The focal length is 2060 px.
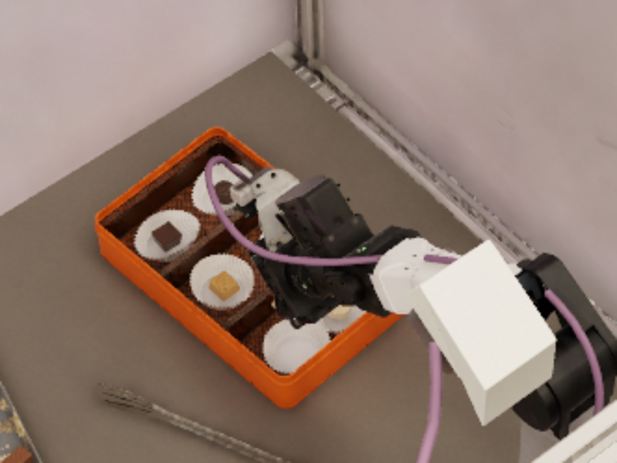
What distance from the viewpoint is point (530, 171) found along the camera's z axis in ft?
7.720

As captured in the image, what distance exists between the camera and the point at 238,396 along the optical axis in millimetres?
2261

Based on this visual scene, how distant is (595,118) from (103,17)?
56.8 cm

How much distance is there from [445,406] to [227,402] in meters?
0.237

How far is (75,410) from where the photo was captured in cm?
225.7

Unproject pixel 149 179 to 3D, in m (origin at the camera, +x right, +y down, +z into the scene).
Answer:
(-0.184, -0.060, 2.386)

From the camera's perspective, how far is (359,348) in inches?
90.10

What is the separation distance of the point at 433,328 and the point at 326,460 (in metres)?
1.121

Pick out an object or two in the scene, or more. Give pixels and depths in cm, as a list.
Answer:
- white paper cup [201,287]: 233.7 cm
- orange box [283,389]: 222.0 cm

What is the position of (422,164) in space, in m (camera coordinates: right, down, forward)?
(0.139, -0.081, 2.526)

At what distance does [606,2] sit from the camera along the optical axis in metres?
2.046

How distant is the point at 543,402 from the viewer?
5.780ft

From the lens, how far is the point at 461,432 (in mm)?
2226

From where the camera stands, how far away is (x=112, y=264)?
7.794 ft
